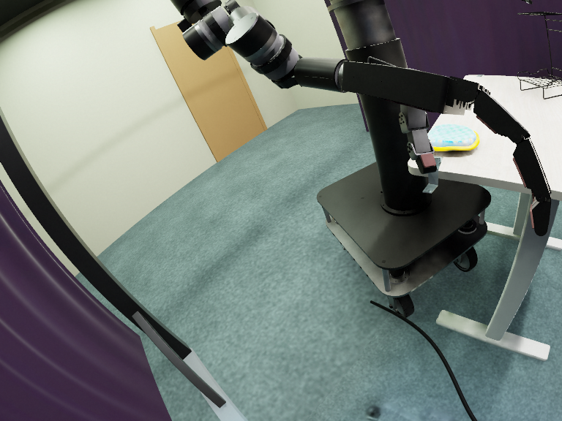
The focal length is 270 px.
Q1. Measure the straight-line distance from the spot at pixel <47, 224> to the oval teal sponge at <461, 135>. Answer in m. Number only.
A1. 1.211

Q2. Which lies at the greater depth: the oval teal sponge at <461, 135> or the spot at pixel <522, 354>?
A2. spot at pixel <522, 354>

Q3. How far into the scene is the spot at pixel <47, 224>, counting from the camera, in m? Number only.
A3. 0.676

Q4. For this image, determine the depth of the spot at pixel <540, 171>. Answer in m. Number only.
A4. 0.150

Q5. Would you say the spot at pixel <509, 152> sits under 0.7 metres away from the camera? Answer yes or no.
A5. yes

Q6. Which is closer to the camera if you compare the spot at pixel <406, 150> and the spot at pixel <180, 344>?
A6. spot at pixel <406, 150>

